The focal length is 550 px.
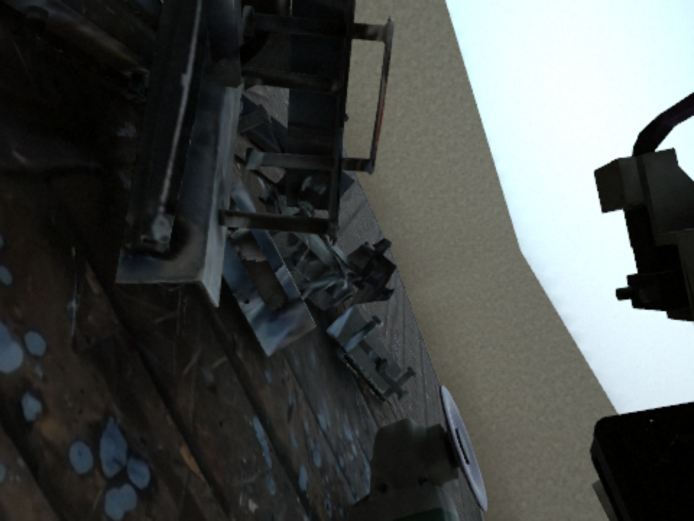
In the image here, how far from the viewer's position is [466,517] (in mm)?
889

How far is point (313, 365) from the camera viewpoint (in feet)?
1.572

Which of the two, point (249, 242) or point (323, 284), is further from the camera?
point (323, 284)

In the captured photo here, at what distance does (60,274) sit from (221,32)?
0.425 feet

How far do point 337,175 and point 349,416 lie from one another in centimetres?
29.5

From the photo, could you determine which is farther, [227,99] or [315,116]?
[315,116]

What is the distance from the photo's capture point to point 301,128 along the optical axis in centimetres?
35.0

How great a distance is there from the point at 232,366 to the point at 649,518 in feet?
0.775

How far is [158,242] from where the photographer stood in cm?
23.1

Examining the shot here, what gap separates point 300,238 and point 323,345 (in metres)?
0.146

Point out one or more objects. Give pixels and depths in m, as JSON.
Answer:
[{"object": "metal bracket", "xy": [258, 274], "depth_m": 0.332}]

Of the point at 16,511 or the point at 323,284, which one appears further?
the point at 323,284

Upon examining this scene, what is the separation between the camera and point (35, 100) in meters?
0.249

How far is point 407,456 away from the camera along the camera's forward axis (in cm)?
38.0

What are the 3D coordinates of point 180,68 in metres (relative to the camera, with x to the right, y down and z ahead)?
(-0.078, -0.090, 0.261)

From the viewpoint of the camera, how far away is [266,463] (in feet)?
1.020

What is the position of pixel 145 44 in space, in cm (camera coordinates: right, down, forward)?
(-11.1, -12.0, 30.9)

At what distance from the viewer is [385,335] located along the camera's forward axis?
0.869 metres
